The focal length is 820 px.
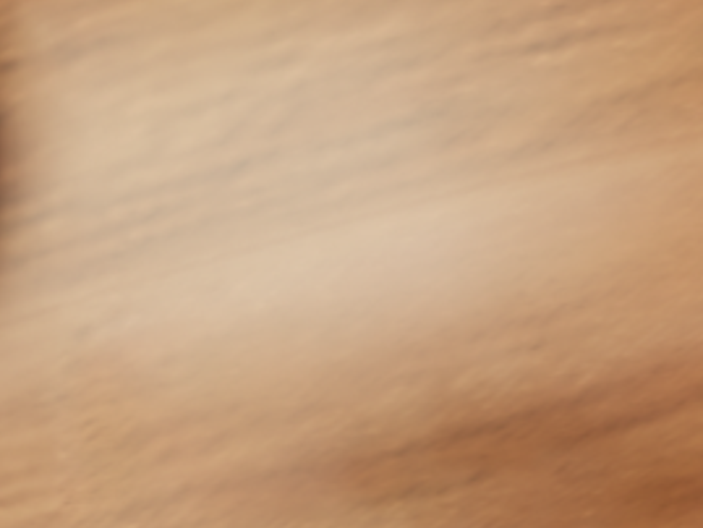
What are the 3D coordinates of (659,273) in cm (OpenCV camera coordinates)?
(5.6, 0.1, 14.1)

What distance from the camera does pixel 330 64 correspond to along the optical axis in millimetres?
141

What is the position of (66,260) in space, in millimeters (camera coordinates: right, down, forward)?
(-54, -1, 149)

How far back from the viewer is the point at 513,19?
13.8cm

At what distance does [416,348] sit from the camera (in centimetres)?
14.6

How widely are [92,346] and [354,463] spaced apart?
5.4 centimetres

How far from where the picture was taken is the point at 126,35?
0.143 m

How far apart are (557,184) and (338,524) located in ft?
0.247

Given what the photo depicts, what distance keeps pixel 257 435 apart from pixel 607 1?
0.102 metres

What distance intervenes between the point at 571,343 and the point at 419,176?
0.133ft

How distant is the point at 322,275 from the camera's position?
145 mm

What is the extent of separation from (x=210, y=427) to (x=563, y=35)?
3.78 inches

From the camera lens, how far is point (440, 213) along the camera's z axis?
14.3 cm

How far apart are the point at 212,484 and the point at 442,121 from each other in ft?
0.262

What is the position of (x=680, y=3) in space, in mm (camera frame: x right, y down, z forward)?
(58, -48, 135)

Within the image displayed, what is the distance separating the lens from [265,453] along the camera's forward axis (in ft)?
0.492

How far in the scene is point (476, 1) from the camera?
0.453 ft

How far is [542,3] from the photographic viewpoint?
0.137 metres
